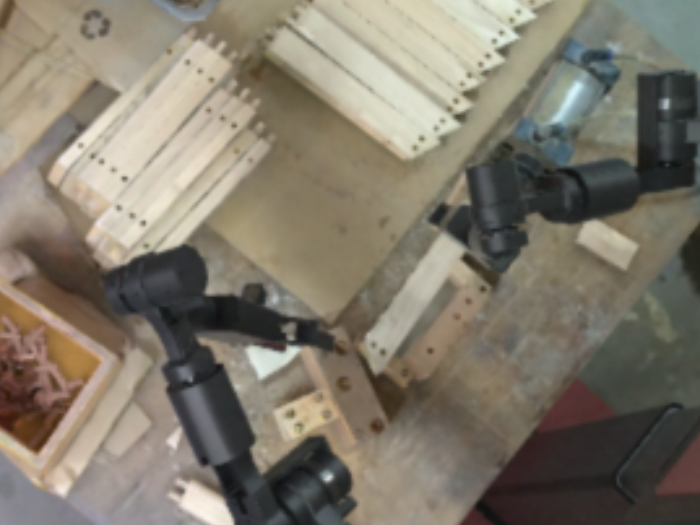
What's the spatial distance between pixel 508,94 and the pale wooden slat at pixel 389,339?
46 cm.
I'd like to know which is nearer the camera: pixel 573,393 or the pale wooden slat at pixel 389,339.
The pale wooden slat at pixel 389,339.
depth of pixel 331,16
211 cm.
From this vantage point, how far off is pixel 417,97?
209 cm.
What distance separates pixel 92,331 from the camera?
197 cm.
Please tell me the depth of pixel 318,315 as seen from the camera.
205 cm.
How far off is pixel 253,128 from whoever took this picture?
204 cm.
